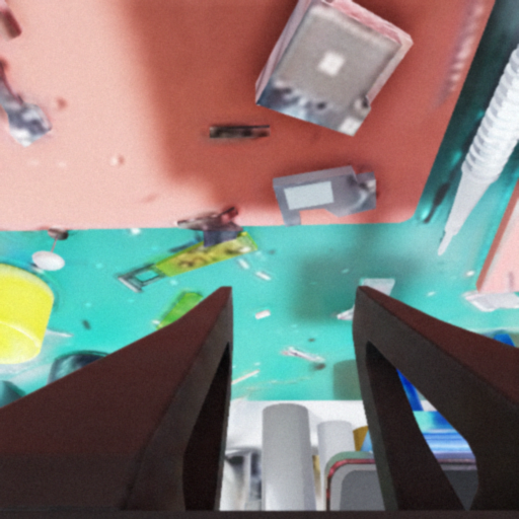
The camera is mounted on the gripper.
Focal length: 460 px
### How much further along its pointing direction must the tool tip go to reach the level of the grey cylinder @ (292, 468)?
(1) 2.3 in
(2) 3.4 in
2

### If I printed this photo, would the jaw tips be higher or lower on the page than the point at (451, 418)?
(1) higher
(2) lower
1

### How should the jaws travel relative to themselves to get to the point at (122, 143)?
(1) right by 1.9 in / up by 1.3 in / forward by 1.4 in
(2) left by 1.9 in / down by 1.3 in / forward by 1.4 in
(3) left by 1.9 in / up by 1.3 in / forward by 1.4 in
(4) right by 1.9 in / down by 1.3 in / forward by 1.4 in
3

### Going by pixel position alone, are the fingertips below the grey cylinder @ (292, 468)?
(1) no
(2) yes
1

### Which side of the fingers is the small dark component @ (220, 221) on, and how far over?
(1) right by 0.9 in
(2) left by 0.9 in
2

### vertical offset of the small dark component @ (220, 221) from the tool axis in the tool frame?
up by 0.1 in

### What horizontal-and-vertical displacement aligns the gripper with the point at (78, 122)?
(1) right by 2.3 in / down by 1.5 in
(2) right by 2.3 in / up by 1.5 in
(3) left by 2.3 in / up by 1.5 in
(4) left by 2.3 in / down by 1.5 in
3

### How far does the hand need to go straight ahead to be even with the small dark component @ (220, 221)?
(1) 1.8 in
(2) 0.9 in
1

